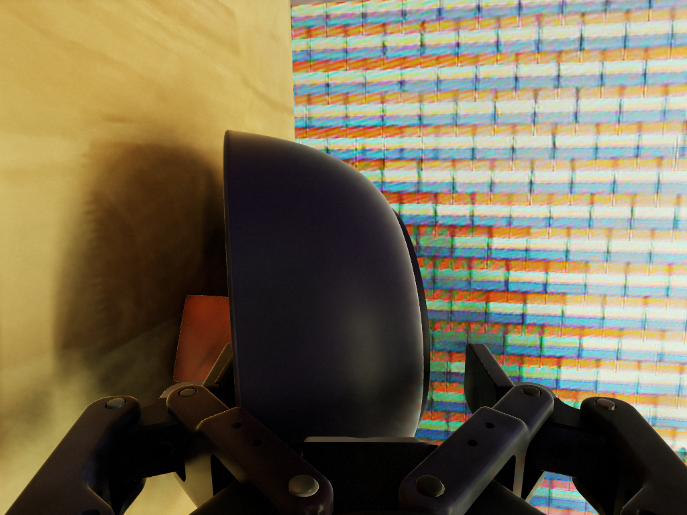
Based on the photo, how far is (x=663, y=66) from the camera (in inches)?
20.07

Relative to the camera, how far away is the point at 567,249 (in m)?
0.55

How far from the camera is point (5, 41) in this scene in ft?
0.43

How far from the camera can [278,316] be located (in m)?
0.13

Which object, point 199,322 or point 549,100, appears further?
point 549,100

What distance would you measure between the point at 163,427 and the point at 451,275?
48.9cm

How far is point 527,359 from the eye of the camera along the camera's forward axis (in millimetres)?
581

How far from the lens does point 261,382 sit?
125 mm

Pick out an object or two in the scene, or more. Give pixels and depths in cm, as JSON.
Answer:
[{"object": "black bowl", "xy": [349, 340], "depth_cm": 13.6}]

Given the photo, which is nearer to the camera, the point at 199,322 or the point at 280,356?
the point at 280,356

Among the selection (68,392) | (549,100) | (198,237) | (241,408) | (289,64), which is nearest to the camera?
(241,408)

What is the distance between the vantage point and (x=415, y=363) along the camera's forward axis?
155 mm

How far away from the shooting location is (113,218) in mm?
175

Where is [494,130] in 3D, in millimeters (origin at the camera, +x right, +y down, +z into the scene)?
(178, -150, 549)

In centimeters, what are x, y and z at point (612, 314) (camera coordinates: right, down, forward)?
(32.0, 6.8, 55.6)

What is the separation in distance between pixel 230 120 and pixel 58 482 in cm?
20.6

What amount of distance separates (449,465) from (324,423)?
0.04m

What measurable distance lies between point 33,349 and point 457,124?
50.9cm
